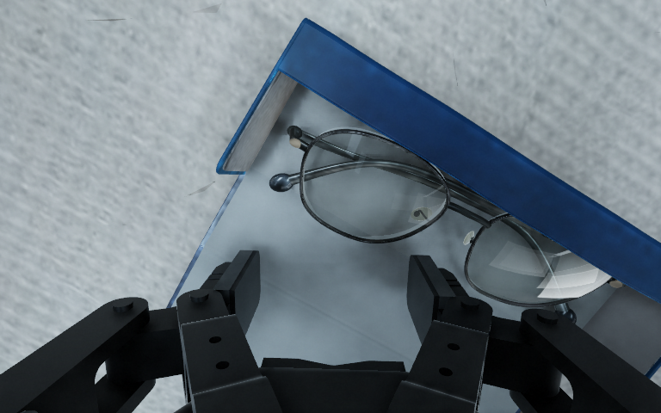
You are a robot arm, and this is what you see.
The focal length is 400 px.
| forward distance from the fingertips along the approach axis to pixel (335, 328) (mm) | 10 |
| lateral correction for pixel (304, 317) | left |
| range to pixel (169, 302) from gripper tips (mm) | 72 |
